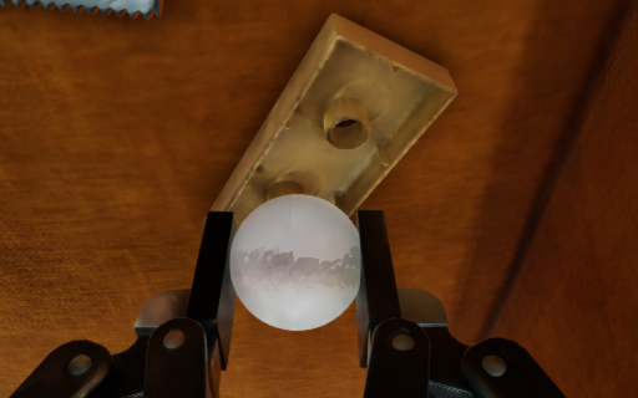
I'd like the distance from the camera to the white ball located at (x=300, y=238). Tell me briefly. 0.127 m from the camera.
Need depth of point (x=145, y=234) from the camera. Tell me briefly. 0.196 m, roughly.
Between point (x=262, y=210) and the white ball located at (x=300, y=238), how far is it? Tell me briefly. Estimated: 0.015 m.
